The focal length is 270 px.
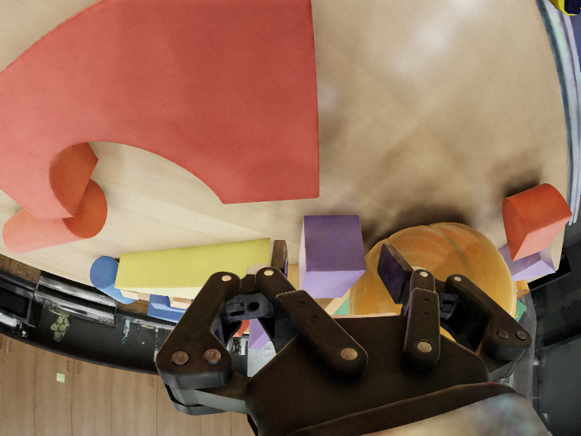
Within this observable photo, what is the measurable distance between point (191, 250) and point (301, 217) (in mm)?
103

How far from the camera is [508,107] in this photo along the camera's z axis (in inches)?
3.46

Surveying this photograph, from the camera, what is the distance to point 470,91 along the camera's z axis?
0.281 ft

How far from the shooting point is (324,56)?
0.080 meters

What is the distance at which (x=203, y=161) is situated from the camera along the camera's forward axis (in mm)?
73

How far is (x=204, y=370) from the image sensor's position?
6.4 centimetres

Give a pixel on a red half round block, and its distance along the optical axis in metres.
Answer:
(525, 237), 0.119 metres

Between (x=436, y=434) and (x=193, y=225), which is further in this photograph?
(x=193, y=225)

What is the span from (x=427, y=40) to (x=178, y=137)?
0.088m

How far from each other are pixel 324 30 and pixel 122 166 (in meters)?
0.121

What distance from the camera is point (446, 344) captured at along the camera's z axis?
3.00 inches

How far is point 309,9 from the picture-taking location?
0.122 ft

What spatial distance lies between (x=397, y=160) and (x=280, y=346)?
104 mm

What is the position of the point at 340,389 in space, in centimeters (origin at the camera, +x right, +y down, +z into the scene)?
(1.4, 4.8, 6.3)

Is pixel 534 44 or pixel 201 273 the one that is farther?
pixel 201 273

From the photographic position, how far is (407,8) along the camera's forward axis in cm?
6.1

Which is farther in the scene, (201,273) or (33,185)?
(201,273)

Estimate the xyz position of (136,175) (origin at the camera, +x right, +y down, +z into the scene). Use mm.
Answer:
(-87, -24, 133)
